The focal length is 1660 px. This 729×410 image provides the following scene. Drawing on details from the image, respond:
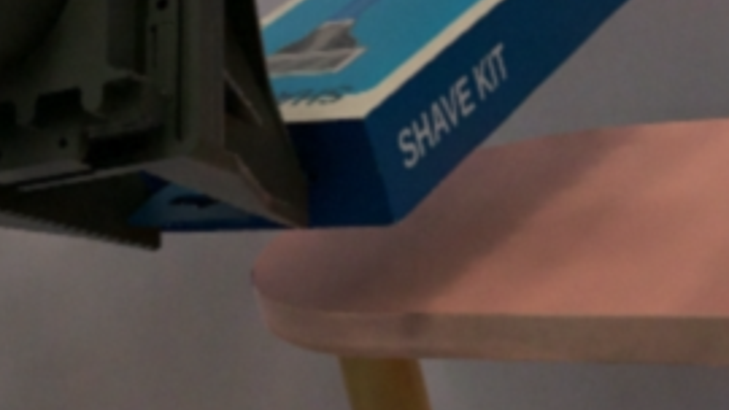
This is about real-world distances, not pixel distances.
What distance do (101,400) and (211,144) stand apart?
249 mm

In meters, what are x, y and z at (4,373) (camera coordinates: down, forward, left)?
(0.058, 0.580, 0.125)

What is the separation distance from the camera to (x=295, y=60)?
0.52m

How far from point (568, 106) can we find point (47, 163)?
0.38 meters

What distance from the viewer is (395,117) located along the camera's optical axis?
0.47 metres

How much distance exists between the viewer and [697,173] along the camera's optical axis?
1.798 ft

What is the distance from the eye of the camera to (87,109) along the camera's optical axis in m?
0.39

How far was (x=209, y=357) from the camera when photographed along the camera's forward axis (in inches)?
26.48

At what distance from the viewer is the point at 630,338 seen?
44.5 cm

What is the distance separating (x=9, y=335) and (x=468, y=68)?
19.5 cm

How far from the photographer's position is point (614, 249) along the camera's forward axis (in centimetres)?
49.6

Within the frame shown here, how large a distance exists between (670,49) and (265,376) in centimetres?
21.9

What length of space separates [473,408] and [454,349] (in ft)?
1.14

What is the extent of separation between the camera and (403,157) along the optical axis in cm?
47.1

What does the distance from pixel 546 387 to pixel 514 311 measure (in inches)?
13.23

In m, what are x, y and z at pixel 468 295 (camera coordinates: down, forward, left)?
(0.027, 0.489, -0.031)

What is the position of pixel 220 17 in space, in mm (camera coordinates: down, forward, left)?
(-45, 404, 35)

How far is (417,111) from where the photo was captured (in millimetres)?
478
